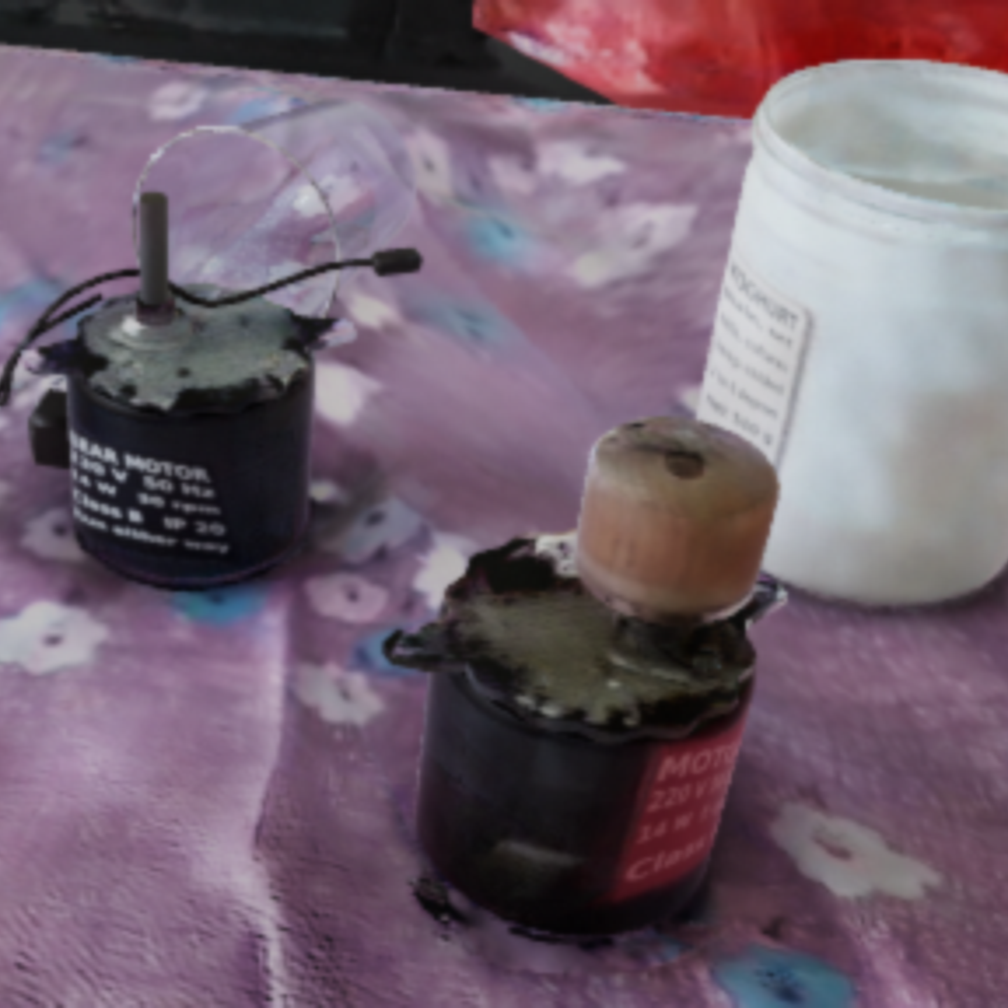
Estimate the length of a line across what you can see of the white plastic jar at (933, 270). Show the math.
Physical size ≈ 13.4 cm
Opposite edges: (869, 601), (973, 66)
Size in the image = √((973 - 869)² + (601 - 66)²) = 545 px
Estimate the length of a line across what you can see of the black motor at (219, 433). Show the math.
Physical size ≈ 6.9 cm
Opposite edges: (76, 336), (307, 494)
Size in the image = √((307 - 76)² + (494 - 336)²) = 280 px
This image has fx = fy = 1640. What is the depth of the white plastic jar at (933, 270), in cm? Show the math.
Depth = focal length · physical size / size in the image = 1640 · 13.4 / 545 = 40.3 cm
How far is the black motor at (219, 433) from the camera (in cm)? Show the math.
Depth = focal length · physical size / size in the image = 1640 · 6.9 / 280 = 40.4 cm
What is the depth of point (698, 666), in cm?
30.0
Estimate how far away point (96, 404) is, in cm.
38.3
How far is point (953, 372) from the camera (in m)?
0.362
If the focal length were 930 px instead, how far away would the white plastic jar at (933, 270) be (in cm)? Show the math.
Depth = focal length · physical size / size in the image = 930 · 13.4 / 545 = 22.9 cm
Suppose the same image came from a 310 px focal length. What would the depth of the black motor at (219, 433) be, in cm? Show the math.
Depth = focal length · physical size / size in the image = 310 · 6.9 / 280 = 7.6 cm
